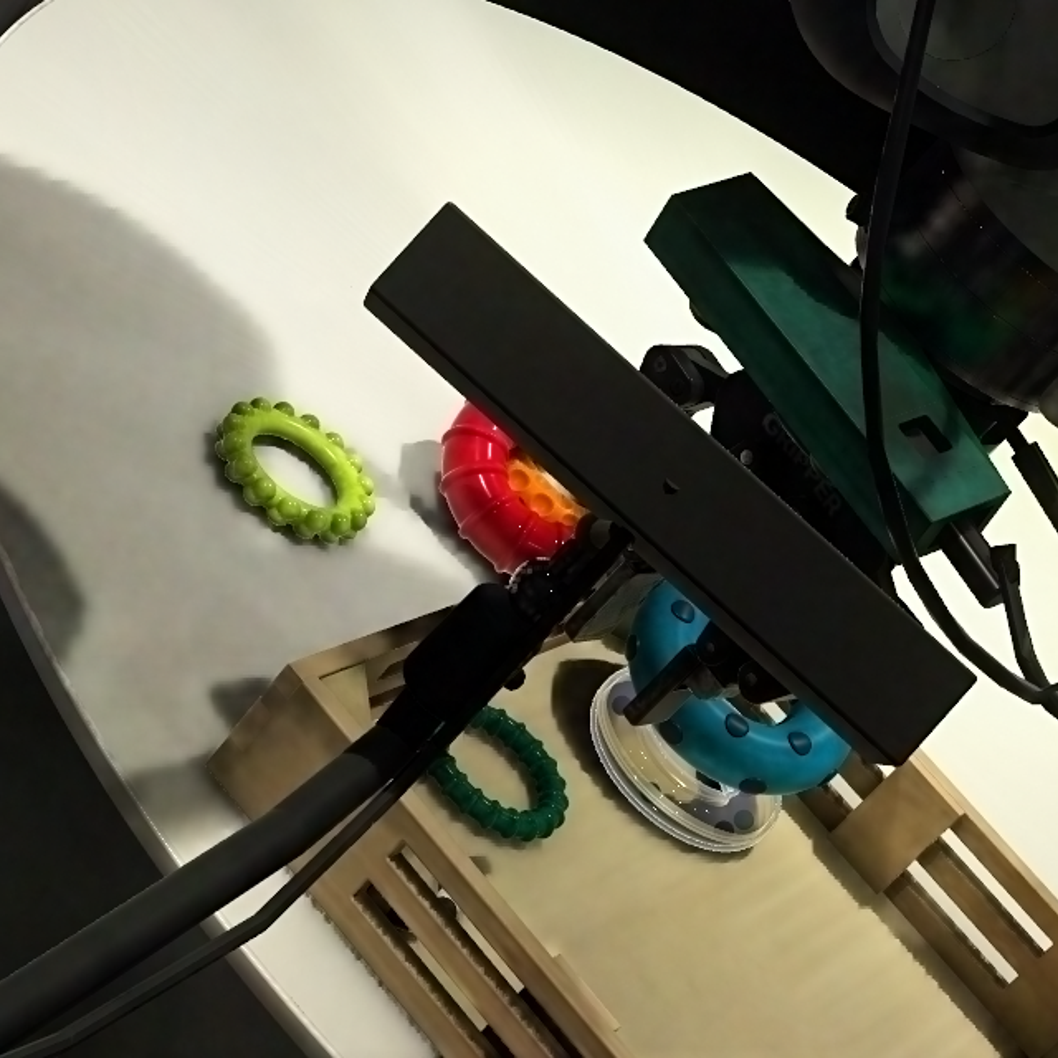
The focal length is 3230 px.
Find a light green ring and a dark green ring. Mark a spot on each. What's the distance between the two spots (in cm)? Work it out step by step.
Light green ring: pixel (338, 465), depth ≈ 124.9 cm
Dark green ring: pixel (511, 734), depth ≈ 118.4 cm
Difference in the image plane ≈ 11.8 cm
Depth difference = 124.9 − 118.4 = 6.5 cm
Straight-line distance = √(difference in the image plane² + depth difference²) = √(11.8² + 6.5²) = 13.5 cm
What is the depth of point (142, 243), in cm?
130.3
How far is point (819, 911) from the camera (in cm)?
123.4
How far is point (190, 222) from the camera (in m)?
1.34
